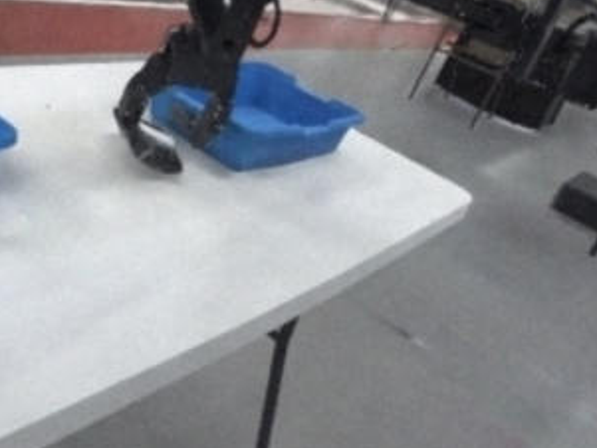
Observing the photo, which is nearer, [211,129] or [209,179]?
[211,129]

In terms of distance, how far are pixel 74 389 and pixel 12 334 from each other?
0.244ft

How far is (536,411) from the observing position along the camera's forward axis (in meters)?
2.201

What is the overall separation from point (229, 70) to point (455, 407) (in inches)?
60.24

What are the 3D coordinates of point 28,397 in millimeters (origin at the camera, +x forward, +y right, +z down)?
(503, -198, 127)

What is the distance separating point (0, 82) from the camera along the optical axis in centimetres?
97.5

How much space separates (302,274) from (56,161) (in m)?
0.325

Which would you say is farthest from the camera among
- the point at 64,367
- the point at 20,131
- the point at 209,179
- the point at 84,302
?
the point at 209,179

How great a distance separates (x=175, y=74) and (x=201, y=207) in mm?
174

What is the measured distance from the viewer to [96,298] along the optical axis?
632 mm

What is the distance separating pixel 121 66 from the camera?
1.219m

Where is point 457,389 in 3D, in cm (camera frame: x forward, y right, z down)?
(214.3, 44.6, 47.3)

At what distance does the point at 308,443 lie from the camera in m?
1.708

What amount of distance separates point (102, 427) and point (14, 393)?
1067 mm

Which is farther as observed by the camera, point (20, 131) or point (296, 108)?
point (296, 108)

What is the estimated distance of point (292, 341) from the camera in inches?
80.23

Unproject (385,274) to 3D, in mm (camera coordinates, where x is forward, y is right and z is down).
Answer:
(2616, 303, 178)

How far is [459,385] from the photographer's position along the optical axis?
85.26 inches

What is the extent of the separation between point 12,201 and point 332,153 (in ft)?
1.979

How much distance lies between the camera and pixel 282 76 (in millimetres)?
1240

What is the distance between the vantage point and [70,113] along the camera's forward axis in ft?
3.162

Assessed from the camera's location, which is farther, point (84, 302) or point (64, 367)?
point (84, 302)

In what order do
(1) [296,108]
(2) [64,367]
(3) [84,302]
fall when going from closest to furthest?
1. (2) [64,367]
2. (3) [84,302]
3. (1) [296,108]
